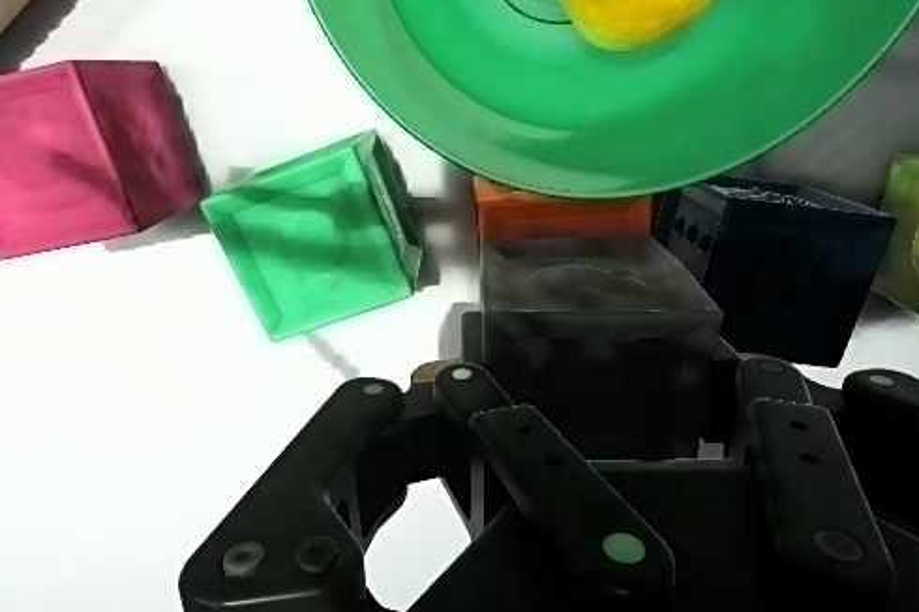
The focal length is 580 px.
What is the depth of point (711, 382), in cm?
13.3
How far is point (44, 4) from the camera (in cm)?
21.7
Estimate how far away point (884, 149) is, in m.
0.226
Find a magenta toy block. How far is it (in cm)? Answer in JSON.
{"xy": [62, 145], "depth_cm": 18.4}
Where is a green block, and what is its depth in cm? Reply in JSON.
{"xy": [334, 233], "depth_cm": 19.3}
